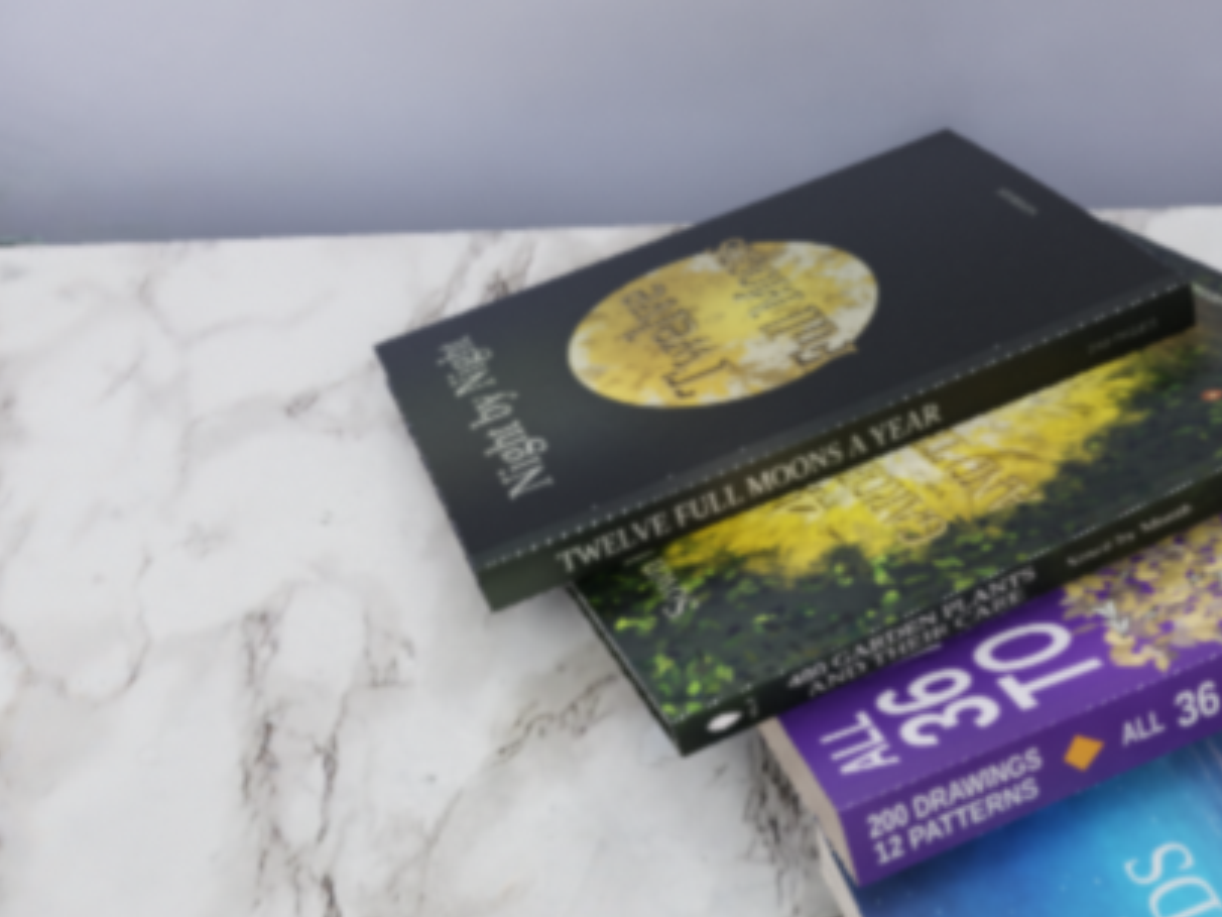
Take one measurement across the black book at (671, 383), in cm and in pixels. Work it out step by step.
Real size ~ 21.6 cm
Edge pixels: (430, 480), (1094, 215)
Size in the image = sqrt((1094 - 430)**2 + (480 - 215)**2) = 715 px
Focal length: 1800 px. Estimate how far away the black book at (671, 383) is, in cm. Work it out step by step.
Depth = focal length * real size / size in the image = 1800 * 21.6 / 715 = 54.4 cm
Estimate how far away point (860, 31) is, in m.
0.632
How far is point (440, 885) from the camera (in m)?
0.474
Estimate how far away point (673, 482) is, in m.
0.484
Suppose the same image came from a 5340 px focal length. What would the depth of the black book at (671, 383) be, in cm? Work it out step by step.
Depth = focal length * real size / size in the image = 5340 * 21.6 / 715 = 161.3 cm
